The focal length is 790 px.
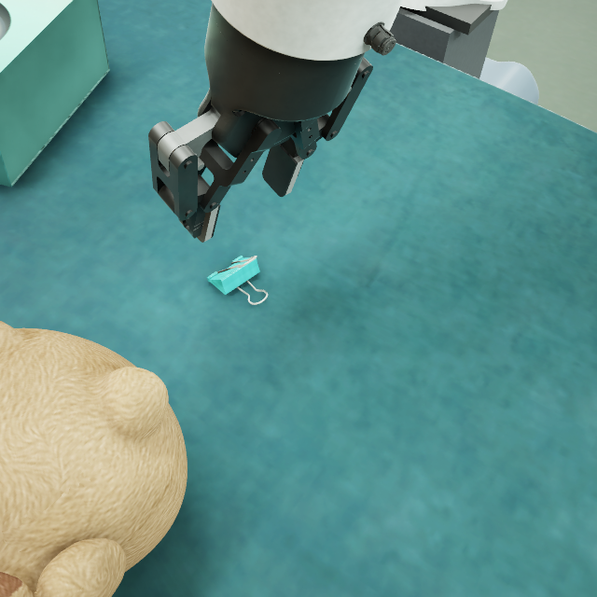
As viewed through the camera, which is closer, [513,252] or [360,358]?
[360,358]

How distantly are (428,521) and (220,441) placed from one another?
0.416ft

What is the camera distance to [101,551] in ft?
1.05

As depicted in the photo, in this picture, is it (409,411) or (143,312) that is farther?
(143,312)

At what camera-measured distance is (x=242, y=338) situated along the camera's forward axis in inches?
20.07

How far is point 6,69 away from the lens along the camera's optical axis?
0.54m

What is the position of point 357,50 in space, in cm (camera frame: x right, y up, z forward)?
(2.5, 10.6, 33.5)

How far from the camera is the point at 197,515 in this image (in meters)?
0.43

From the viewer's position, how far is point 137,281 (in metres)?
0.54

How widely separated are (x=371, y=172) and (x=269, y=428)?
0.821ft

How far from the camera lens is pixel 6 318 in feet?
1.66

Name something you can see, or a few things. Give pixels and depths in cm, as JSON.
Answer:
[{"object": "teal binder clip", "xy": [225, 280], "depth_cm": 52.5}]

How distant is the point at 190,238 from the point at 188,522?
21.6 centimetres

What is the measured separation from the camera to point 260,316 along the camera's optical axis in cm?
52.3

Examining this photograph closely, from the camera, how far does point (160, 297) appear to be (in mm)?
527

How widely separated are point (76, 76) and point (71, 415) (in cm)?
38.9

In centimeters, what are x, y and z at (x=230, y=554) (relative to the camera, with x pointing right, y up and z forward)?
(-3.6, -13.6, 41.7)

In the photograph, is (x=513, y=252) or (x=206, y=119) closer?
(x=206, y=119)
